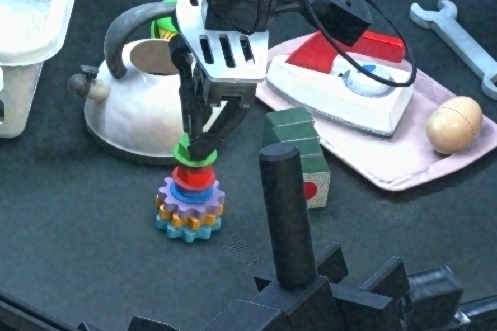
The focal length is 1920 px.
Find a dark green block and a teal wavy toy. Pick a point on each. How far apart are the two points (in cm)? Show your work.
Dark green block: at (270, 117), depth ≈ 160.9 cm
Teal wavy toy: at (191, 234), depth ≈ 151.9 cm
Gap across the image ≈ 11.5 cm
Depth gap = 160.9 - 151.9 = 9.0 cm
Straight-line distance = sqrt(gap across the image^2 + depth gap^2) = sqrt(11.5^2 + 9.0^2) = 14.6 cm
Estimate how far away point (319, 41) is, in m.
1.66
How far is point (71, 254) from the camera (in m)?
1.50
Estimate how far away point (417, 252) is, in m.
1.54
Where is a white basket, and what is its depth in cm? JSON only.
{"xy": [20, 26], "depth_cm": 174.7}
